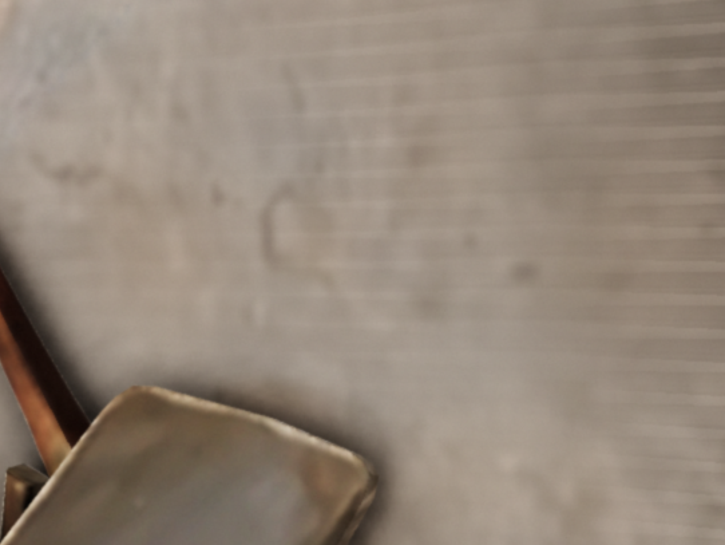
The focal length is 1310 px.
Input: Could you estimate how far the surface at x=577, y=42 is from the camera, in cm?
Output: Somewhere near 23.9 centimetres.
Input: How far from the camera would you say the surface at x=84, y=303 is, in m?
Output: That's 0.288 metres.
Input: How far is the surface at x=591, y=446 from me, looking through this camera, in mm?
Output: Roughly 242 millimetres from the viewpoint.
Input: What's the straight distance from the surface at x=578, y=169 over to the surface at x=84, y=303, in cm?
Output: My estimate is 11.4 centimetres.
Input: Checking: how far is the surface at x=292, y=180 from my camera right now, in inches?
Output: The camera is 10.5 inches from the surface at x=292, y=180.
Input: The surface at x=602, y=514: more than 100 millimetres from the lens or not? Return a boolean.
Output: True
